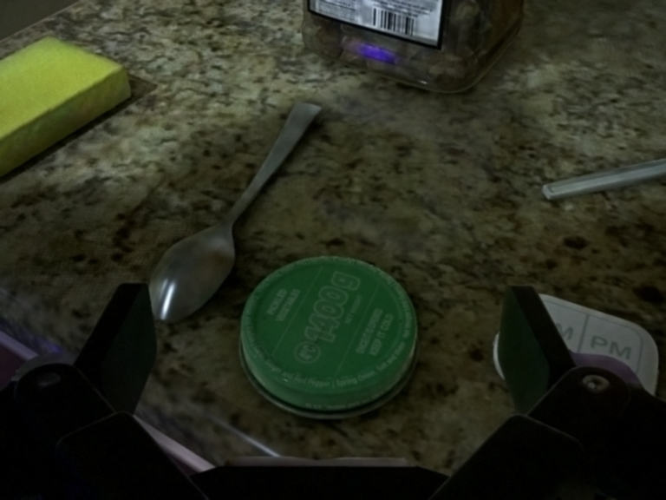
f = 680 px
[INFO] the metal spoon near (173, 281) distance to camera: 12 inches
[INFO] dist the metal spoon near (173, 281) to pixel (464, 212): 6 inches
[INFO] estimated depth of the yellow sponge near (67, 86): 15 inches
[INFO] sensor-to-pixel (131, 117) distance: 16 inches
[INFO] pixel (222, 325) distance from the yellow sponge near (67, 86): 7 inches
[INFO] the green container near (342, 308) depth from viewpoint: 11 inches
